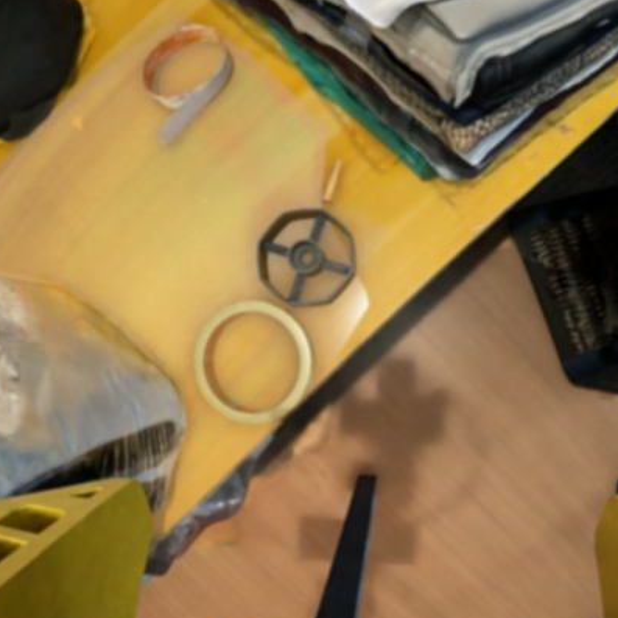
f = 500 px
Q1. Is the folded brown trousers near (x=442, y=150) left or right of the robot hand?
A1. right

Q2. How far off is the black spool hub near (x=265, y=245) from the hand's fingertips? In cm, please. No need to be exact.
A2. 30

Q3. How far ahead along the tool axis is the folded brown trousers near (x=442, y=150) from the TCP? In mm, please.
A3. 290

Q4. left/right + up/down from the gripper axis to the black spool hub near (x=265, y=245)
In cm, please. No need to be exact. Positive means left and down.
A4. [+9, +3]

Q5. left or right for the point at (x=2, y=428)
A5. left

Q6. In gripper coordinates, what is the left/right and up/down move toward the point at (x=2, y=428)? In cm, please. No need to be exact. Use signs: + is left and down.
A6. [+18, +4]

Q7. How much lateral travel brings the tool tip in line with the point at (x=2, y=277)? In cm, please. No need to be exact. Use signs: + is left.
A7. +29

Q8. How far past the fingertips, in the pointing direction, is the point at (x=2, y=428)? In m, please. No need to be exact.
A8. 0.07

